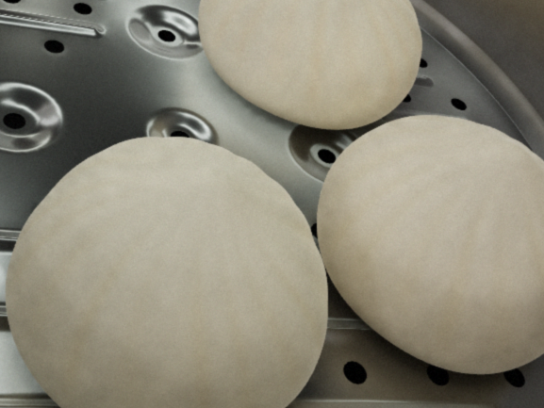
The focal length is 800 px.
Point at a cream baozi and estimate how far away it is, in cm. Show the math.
Pixel: (472, 261)
Edges: (369, 326), (539, 157)
Size in pixels = √((539 - 369)² + (326 - 157)²) = 240 px
Actual size ≈ 6.5 cm
Depth = focal length × actual size / size in pixels = 800 × 6.5 / 240 = 21.7 cm
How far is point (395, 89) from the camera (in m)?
0.28
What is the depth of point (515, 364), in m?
0.22
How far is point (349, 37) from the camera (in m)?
0.26
